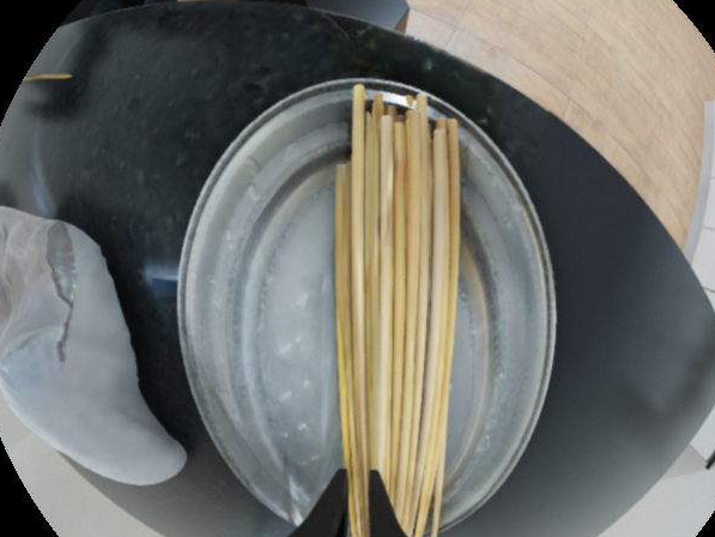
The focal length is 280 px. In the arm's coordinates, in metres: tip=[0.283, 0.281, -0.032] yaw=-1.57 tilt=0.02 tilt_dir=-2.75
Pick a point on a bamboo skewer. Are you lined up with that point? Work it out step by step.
Bamboo skewer: at (437, 283)
Spot straight below the gripper: (362, 416)
Error right in the image ≈ 0.030 m
Error up in the image ≈ 0.066 m
Image right, in the arm's axes = (cos(yaw), sin(yaw)) = (cos(-1.57), sin(-1.57)) = (0.001, -1.000)
Image up, in the arm's axes = (-sin(yaw), cos(yaw)) = (1.000, 0.001)
Move = error right * image right + error up * image up = 0.030 * (0.001, -1.000) + 0.066 * (1.000, 0.001) = (0.066, -0.030) m
New position = tip + move = (0.283, 0.281) + (0.066, -0.030) = (0.349, 0.251) m
Length of the move = sqrt(0.066^2 + (-0.030)^2) = 0.072 m
Lined up (within 0.02 m)? 0.072 >= 0.02, so no
